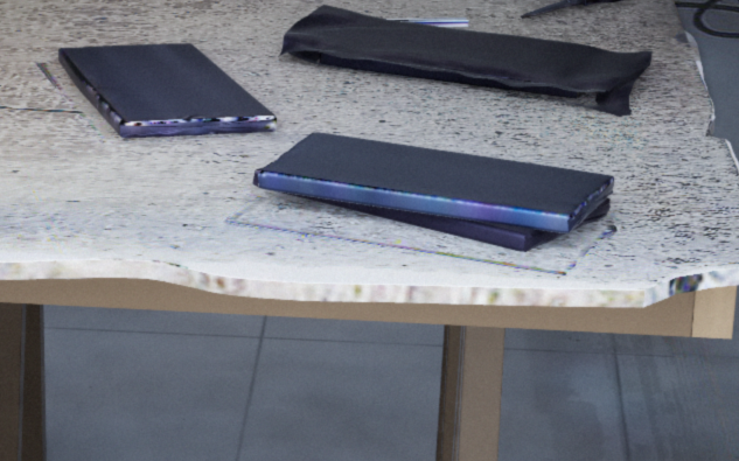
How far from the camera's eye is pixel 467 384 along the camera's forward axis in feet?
10.281

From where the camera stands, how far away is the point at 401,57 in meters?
3.268

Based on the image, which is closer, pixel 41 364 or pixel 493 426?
pixel 493 426

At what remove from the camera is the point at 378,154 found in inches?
110.28

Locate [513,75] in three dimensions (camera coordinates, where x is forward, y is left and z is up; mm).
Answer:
(3224, -164, 177)

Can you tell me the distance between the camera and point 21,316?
149.51 inches

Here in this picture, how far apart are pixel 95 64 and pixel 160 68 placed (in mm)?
74

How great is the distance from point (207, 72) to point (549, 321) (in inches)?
24.03

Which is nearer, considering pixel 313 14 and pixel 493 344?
pixel 493 344

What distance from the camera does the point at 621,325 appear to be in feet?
8.985

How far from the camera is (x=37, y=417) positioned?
4085 millimetres

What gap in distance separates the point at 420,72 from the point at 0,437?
0.921m

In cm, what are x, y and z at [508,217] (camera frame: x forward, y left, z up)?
(265.2, -13.1, 1.2)

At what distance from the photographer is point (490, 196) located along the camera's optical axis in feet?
8.789

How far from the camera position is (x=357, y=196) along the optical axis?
269.8 centimetres

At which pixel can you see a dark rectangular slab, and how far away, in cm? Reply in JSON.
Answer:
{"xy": [318, 169], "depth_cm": 274.0}

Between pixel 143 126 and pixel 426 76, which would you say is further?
pixel 426 76

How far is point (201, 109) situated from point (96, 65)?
0.204m
